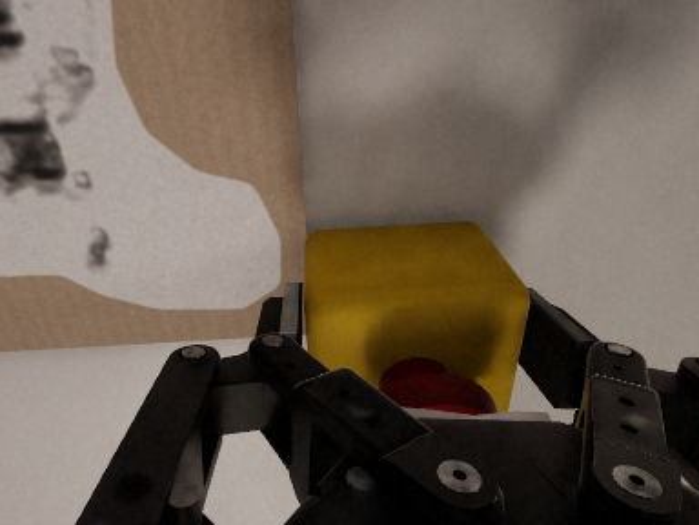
[request] How far away does the spot at pixel 485,108 sit from the point where this was shot (millimetres)?
[reply] Depth: 172 mm.
[request] Which object, the spot at pixel 119,500 or the spot at pixel 388,126, has more distance to the camera?
[reply] The spot at pixel 388,126 sits farther back.
[request] The spot at pixel 455,513 — depth (millimetres)?
[reply] Roughly 66 mm.
[request] Say the depth of the spot at pixel 521,447. Measure in millimetres.
[reply] 90 mm.
[request] Camera distance of the spot at pixel 594,389 (millimetres)?
[reply] Depth: 100 mm.
[request] Where along the depth axis is the spot at pixel 343,265, counting from the camera (millimetres)?
[reply] I'd estimate 159 mm.
[request] Compute the norm of the vector from the spot at pixel 594,389 to the spot at pixel 455,513. Measure in millimetres.
[reply] I'd say 49 mm.
